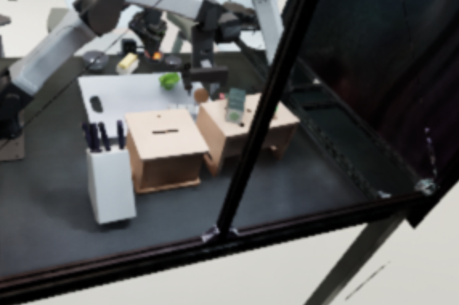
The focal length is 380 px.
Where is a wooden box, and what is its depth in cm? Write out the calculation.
Position in the image: (164, 140)
Opposite edges: (160, 111), (173, 189)
Span in pixels = √((173 - 160)² + (189 - 111)²) = 79 px
Actual span ≈ 17.7 cm
Depth = focal length × actual span / span in pixels = 380 × 17.7 / 79 = 85.1 cm
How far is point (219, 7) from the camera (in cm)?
86.5
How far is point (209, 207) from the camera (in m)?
0.82
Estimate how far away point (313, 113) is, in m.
1.17
